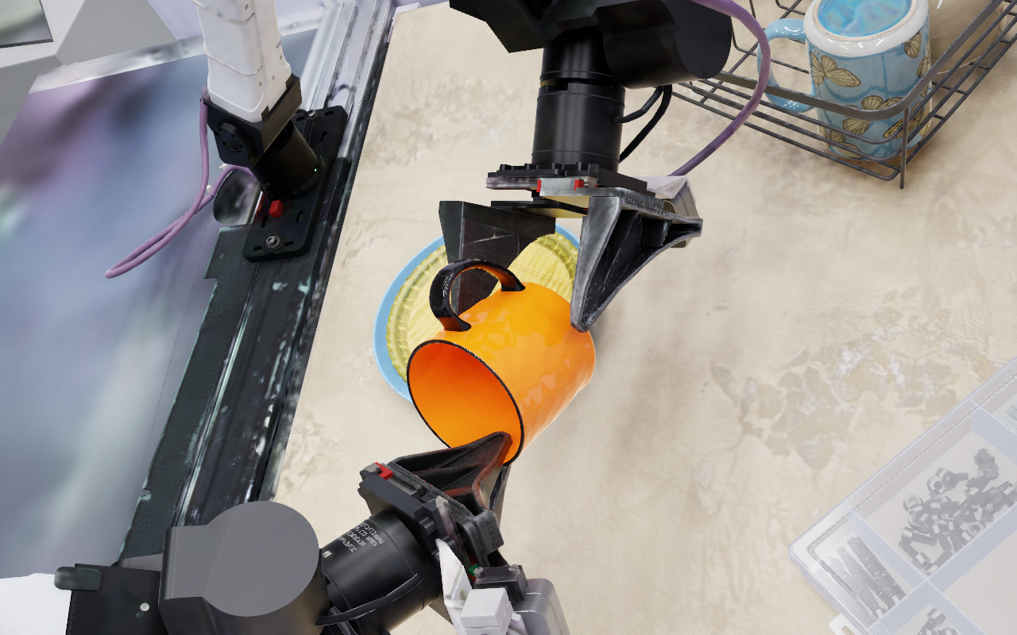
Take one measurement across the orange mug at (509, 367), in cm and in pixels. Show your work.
Actual span ≈ 10.1 cm
Edge pixels: (426, 339), (579, 391)
Span in the image = √((579 − 426)² + (391 − 339)²) = 162 px
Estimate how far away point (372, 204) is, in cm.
102.8
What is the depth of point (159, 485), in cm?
90.4
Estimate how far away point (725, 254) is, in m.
0.840
